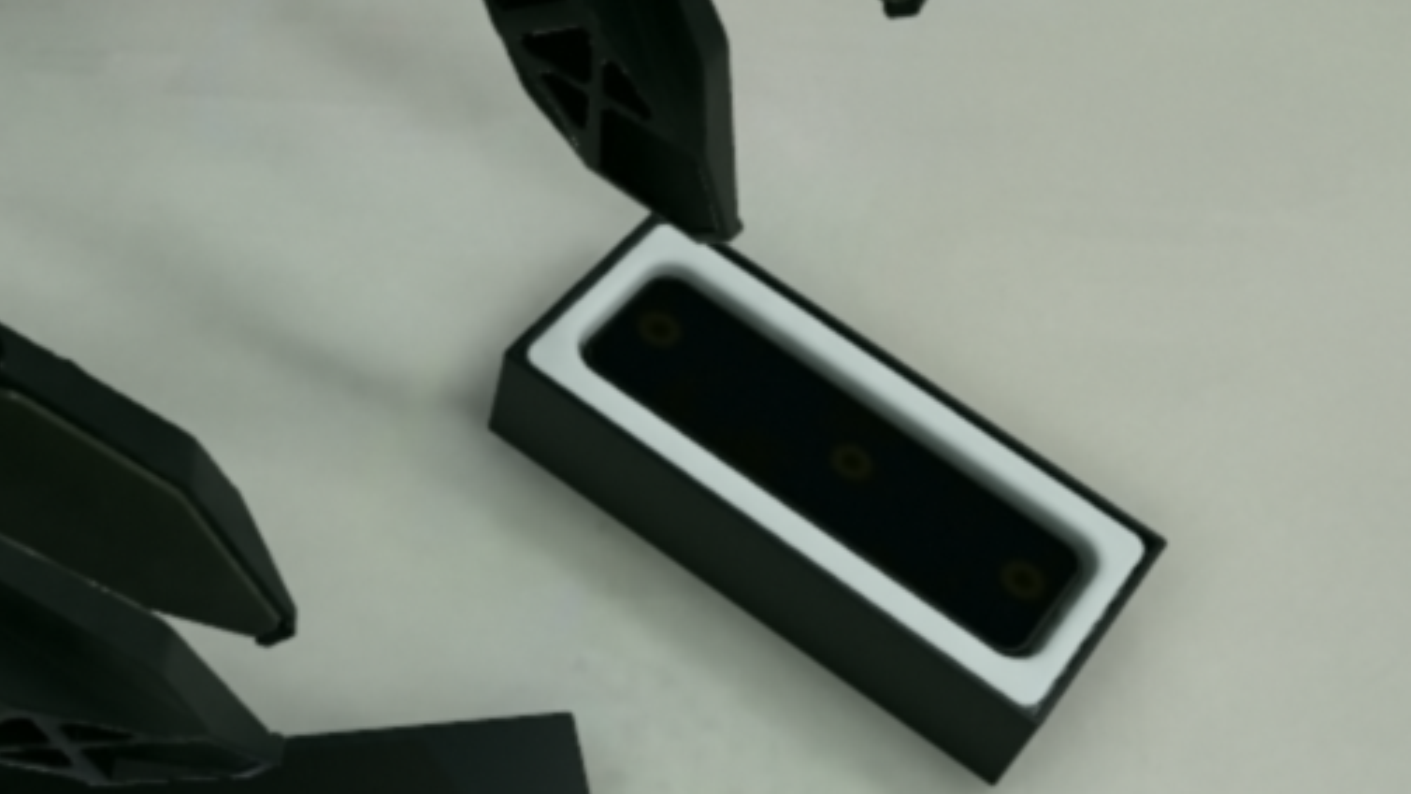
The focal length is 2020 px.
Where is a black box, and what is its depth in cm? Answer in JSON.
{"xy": [736, 523], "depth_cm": 31.7}
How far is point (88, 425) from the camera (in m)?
0.212
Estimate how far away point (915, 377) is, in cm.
33.9
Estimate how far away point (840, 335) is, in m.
0.343
